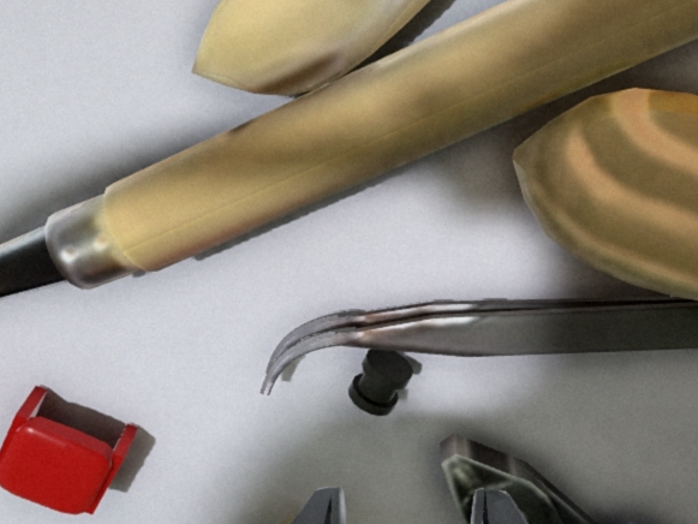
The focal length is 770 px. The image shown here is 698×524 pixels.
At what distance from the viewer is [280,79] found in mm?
90

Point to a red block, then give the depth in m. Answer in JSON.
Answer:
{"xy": [43, 451], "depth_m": 0.118}

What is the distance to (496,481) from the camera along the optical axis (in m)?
0.121

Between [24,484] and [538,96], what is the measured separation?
0.310 ft

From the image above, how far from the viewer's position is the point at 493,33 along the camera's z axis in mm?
84

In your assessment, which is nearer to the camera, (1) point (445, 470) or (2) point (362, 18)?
(2) point (362, 18)

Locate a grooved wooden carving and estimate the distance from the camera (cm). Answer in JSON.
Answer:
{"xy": [580, 173], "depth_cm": 8.7}

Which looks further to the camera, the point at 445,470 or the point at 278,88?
the point at 445,470

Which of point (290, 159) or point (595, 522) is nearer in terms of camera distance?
point (290, 159)

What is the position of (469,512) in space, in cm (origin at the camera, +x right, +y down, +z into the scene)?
(2.0, 4.1, 12.5)

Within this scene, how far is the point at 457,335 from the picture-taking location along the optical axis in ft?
0.357

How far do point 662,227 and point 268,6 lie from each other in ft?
0.168

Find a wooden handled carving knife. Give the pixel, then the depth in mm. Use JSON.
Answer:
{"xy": [327, 129], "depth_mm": 89}

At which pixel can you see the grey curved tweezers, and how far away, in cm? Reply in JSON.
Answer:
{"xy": [573, 333], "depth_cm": 10.8}

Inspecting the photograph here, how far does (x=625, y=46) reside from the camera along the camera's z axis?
0.268ft

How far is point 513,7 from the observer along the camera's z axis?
0.276 ft

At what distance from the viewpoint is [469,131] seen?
0.292 feet

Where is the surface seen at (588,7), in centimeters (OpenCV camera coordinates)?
(2.5, -2.7, 8.1)

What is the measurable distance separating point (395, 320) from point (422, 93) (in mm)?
38

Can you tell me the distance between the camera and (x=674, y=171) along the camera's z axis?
0.085 m

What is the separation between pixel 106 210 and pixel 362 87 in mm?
35
